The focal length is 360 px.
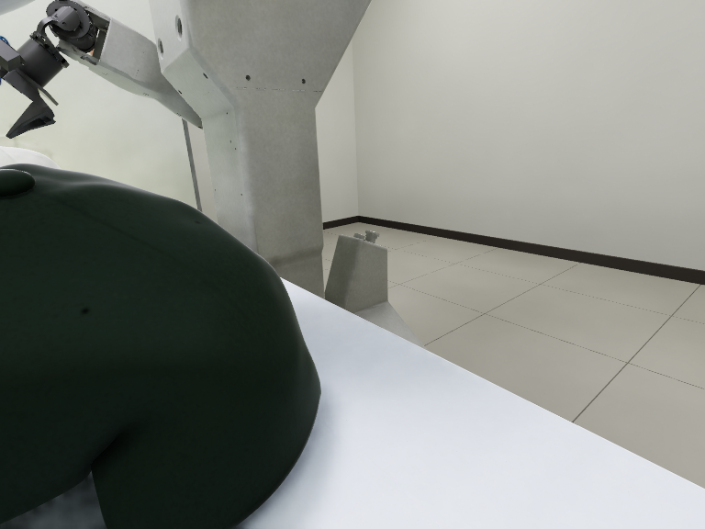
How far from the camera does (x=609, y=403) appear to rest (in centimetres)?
126.2

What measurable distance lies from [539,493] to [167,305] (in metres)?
0.146

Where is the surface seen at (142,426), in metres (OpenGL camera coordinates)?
(-0.062, -0.047, -0.100)

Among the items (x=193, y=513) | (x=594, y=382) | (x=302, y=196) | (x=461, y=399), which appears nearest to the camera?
(x=193, y=513)

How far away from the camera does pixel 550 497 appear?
134 mm

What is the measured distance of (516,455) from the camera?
15.1 centimetres

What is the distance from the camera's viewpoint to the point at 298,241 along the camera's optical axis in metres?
0.682

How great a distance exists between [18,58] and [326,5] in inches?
19.36

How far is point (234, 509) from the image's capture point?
0.385 ft

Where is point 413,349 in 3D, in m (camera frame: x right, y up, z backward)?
(0.037, -0.054, -0.229)

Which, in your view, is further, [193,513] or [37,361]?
[193,513]

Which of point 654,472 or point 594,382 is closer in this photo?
point 654,472

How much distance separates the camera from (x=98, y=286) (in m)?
0.101

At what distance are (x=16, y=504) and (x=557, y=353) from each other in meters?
1.766

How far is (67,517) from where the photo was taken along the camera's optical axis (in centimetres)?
12.4

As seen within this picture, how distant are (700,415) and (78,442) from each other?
65.37 inches

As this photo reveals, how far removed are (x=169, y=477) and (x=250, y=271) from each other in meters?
0.072

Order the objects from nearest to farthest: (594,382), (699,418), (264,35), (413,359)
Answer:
(413,359) → (264,35) → (699,418) → (594,382)

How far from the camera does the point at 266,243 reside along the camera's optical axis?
639 mm

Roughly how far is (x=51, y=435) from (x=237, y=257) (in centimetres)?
7.7

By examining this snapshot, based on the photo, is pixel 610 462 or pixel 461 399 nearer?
pixel 610 462

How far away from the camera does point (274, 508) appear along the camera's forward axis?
129 millimetres

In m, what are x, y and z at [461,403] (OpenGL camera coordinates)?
(0.052, -0.069, -0.181)
